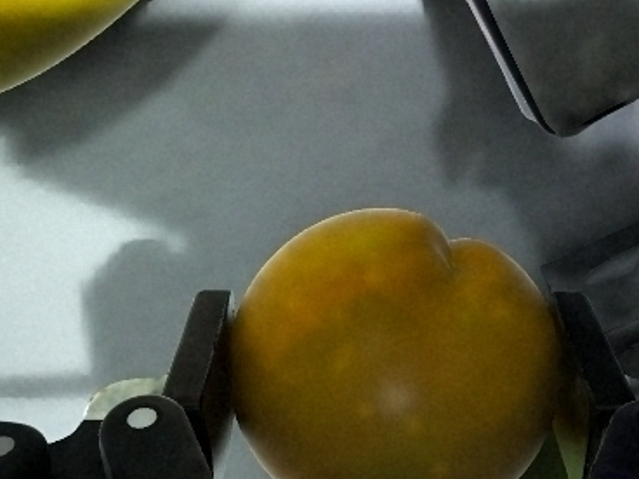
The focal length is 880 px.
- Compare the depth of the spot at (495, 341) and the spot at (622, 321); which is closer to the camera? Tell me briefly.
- The spot at (495, 341).
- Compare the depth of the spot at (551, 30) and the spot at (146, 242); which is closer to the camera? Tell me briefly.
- The spot at (551, 30).
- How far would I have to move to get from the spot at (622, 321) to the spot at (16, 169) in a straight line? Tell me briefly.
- Roughly 171 millimetres in a straight line.
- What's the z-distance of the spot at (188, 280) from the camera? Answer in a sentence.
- It's about 262 millimetres away.
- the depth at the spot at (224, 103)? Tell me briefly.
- Approximately 245 millimetres.
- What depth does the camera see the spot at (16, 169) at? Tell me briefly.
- Somewhere near 254 millimetres.
